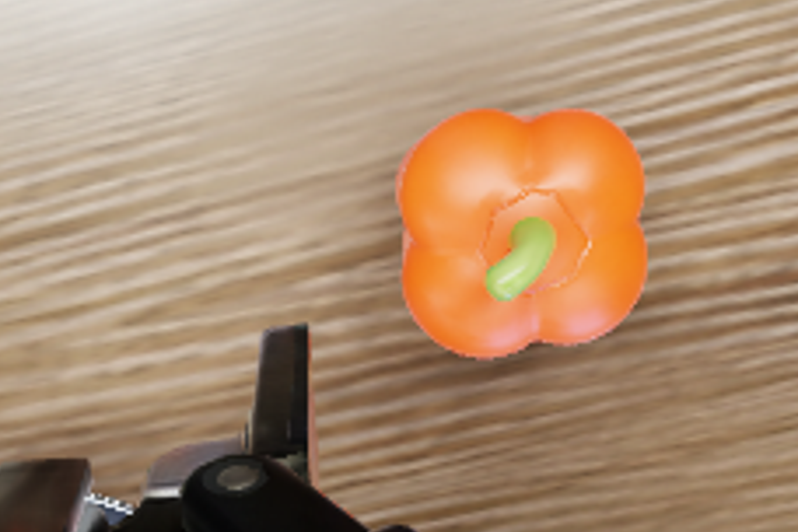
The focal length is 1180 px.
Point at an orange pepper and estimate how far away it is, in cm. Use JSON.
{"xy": [470, 197], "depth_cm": 20.6}
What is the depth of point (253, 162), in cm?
26.3
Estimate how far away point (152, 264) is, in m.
0.267
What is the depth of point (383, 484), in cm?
27.5
